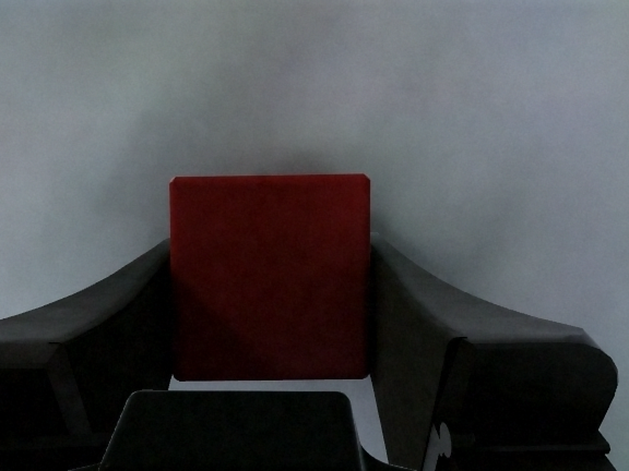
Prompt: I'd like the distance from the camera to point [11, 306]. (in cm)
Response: Close to 14.4 cm.

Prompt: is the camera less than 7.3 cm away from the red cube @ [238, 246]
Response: No

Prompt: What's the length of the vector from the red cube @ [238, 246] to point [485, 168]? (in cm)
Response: My estimate is 9.7 cm.

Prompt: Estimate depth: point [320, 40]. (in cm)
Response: 14.6 cm.

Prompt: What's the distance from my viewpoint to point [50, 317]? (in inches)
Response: Roughly 2.7 in from the viewpoint.

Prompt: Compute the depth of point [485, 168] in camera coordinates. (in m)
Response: Close to 0.151 m.

